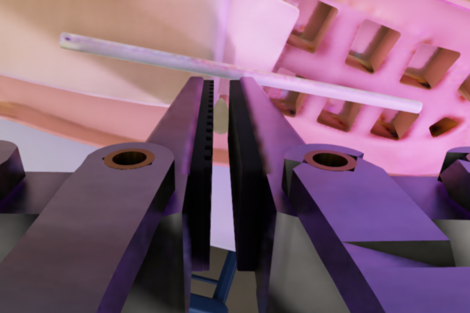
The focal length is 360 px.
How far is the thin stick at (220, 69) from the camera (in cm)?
11.7
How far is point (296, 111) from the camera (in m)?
0.132
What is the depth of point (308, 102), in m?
0.127
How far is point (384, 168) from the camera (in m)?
0.137
